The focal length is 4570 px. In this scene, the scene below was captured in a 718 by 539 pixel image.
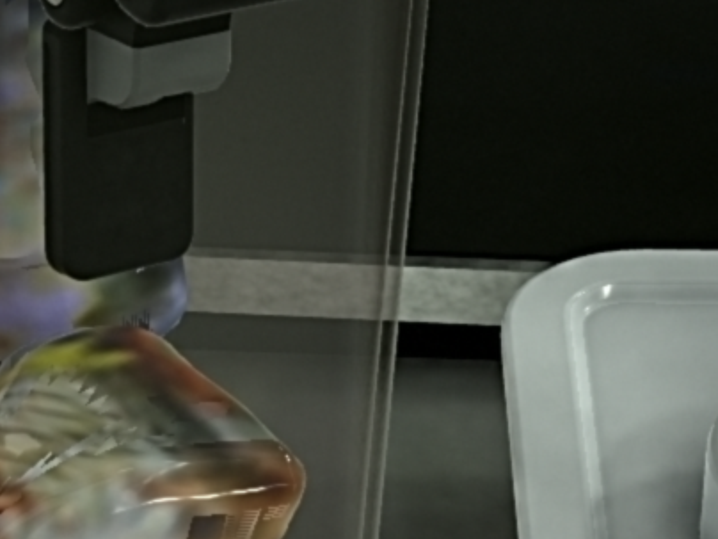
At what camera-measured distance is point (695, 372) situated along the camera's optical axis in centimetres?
73.0

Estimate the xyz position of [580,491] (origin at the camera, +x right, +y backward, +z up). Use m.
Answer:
(0.034, -0.695, -0.034)

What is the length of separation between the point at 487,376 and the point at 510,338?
0.059 m

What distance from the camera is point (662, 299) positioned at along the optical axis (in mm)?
747

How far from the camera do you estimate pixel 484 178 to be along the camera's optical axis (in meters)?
0.803

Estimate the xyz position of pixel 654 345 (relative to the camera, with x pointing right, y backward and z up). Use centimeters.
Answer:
(4.8, -73.6, -1.2)

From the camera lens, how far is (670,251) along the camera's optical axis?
29.74 inches

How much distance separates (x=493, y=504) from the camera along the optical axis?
75.7cm

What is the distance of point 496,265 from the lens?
0.784 m

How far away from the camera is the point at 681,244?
2.578 feet

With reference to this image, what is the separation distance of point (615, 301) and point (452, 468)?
0.043m

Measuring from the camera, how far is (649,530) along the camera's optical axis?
691 millimetres

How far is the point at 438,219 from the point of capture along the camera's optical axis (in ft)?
2.596

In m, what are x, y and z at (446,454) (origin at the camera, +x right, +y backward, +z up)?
(0.015, -0.769, -0.031)

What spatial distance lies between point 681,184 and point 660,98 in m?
0.030

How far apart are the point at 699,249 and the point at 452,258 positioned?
42 mm

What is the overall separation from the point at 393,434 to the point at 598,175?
0.065 meters
